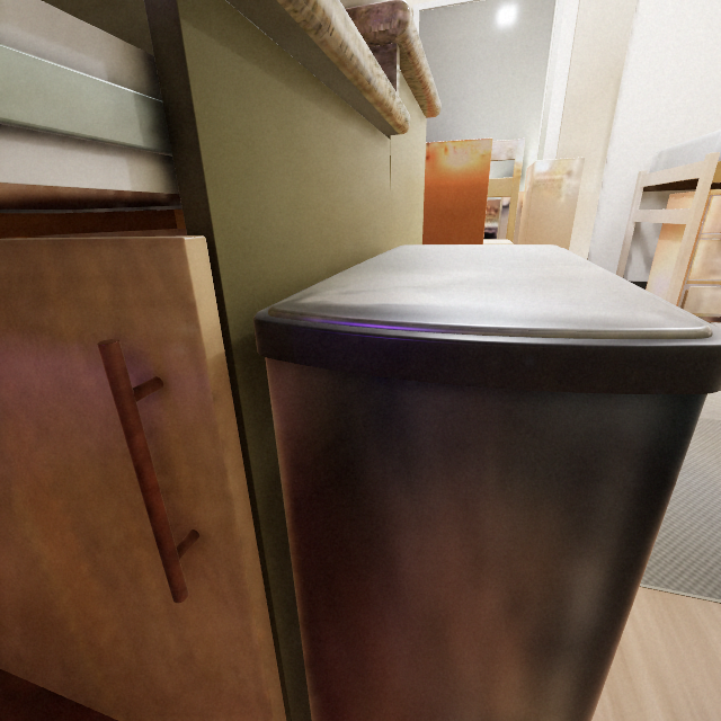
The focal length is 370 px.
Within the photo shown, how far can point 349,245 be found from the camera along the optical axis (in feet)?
1.476

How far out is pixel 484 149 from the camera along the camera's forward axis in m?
1.259

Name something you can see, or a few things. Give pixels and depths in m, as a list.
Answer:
- pedal bin [450, 478]: 0.194 m

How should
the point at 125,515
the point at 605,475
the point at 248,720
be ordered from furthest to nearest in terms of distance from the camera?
the point at 248,720
the point at 125,515
the point at 605,475

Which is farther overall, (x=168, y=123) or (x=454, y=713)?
(x=454, y=713)

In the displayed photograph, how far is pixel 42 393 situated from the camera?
27.6cm

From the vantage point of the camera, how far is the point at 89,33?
0.163 metres

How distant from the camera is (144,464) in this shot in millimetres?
228

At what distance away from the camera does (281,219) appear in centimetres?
28.7

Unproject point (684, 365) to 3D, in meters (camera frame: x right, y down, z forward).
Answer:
(0.132, 0.002, 0.151)

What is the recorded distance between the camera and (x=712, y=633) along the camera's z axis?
2.129 ft

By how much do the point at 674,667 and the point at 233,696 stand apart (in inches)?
27.60

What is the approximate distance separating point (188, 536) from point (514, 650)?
23.4 cm

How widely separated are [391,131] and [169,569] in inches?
23.61

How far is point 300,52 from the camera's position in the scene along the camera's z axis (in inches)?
11.13

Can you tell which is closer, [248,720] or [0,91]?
[0,91]

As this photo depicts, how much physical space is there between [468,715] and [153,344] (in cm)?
33.3

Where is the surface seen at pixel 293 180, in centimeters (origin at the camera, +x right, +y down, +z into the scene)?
(-5.5, -14.6, 30.1)
